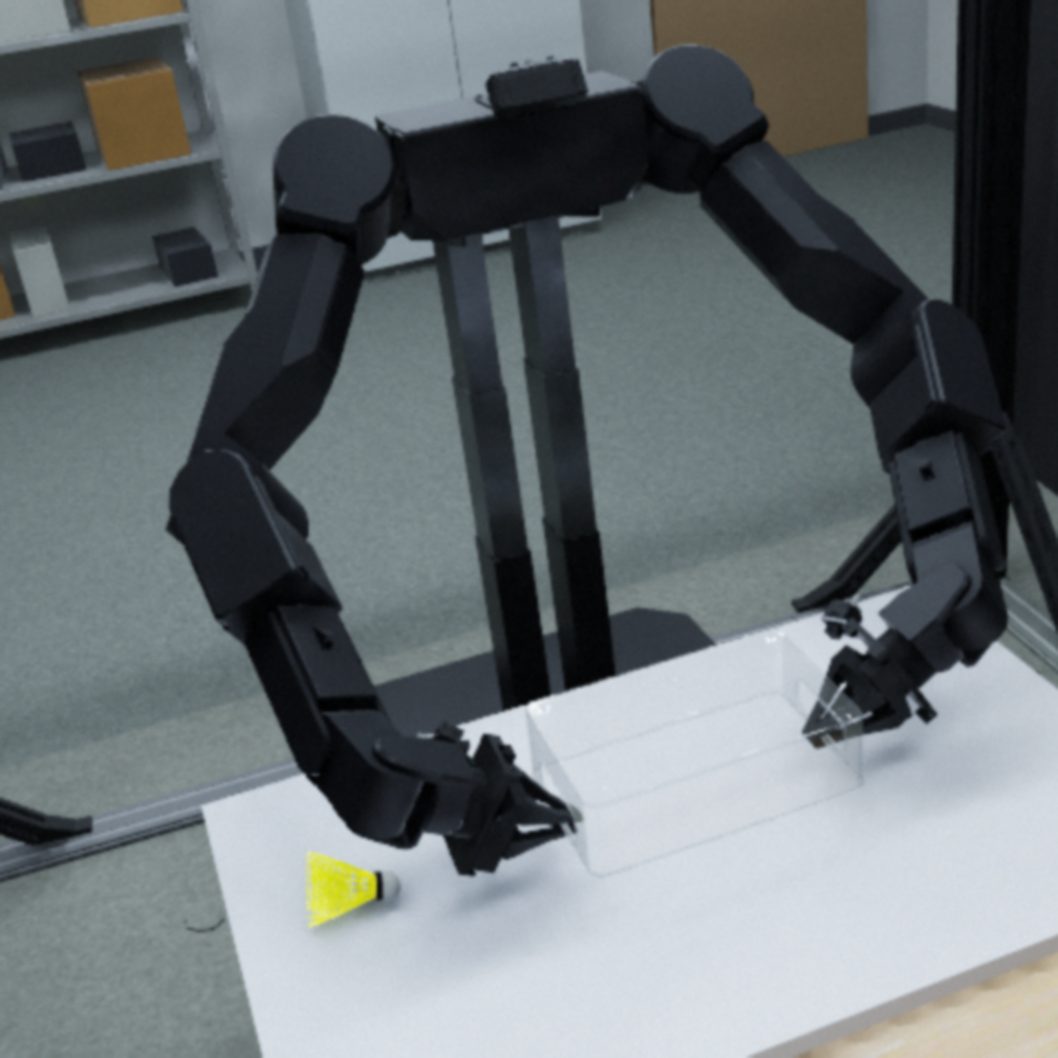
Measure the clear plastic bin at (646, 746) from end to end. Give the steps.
Physical size ~ 25.6 cm
Edges: (559, 793), (848, 696)
Size in the image = sqrt((848 - 559)**2 + (793 - 696)**2) = 305 px
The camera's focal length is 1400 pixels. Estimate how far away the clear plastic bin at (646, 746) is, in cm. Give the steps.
Distance from the camera = focal length * physical size / size in the image = 1400 * 25.6 / 305 = 117.5 cm
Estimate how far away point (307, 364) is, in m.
1.32
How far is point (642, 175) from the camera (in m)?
1.49
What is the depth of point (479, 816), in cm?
112.6
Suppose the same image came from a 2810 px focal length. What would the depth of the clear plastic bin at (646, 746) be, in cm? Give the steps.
Distance from the camera = focal length * physical size / size in the image = 2810 * 25.6 / 305 = 235.9 cm
